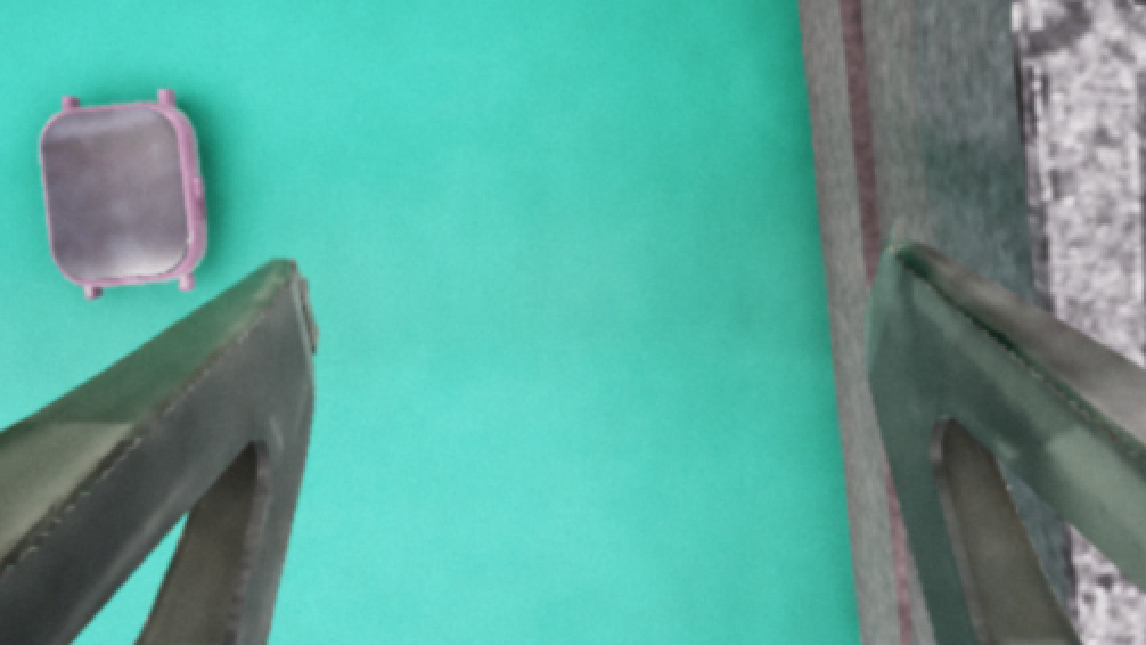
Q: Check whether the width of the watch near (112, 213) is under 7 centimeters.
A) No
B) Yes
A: B
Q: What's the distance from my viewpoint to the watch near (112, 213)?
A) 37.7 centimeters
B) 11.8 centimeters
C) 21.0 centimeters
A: C
